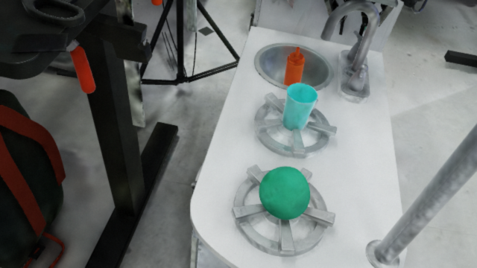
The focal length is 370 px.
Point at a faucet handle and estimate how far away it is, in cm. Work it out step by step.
Pixel: (357, 81)
Opposite edges: (352, 90), (365, 64)
Apparent span = sqrt((365 - 352)**2 + (90 - 64)**2) = 29 px
Physical span ~ 5.5 cm
Distance from the camera = focal length * physical span / apparent span = 370 * 5.5 / 29 = 70.2 cm
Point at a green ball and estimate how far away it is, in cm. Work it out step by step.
Pixel: (279, 198)
Opposite edges: (266, 173), (304, 212)
Apparent span = sqrt((304 - 266)**2 + (212 - 173)**2) = 54 px
Physical span ~ 6.8 cm
Distance from the camera = focal length * physical span / apparent span = 370 * 6.8 / 54 = 46.6 cm
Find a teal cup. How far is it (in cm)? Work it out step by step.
Pixel: (295, 117)
Opposite edges: (286, 128), (306, 84)
Apparent span = sqrt((306 - 286)**2 + (128 - 84)**2) = 48 px
Physical span ~ 7.9 cm
Distance from the camera = focal length * physical span / apparent span = 370 * 7.9 / 48 = 60.9 cm
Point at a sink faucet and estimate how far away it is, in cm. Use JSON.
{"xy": [342, 11], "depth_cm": 64.2}
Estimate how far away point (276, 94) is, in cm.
70.0
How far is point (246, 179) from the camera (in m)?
0.541
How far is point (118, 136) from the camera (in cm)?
73.0
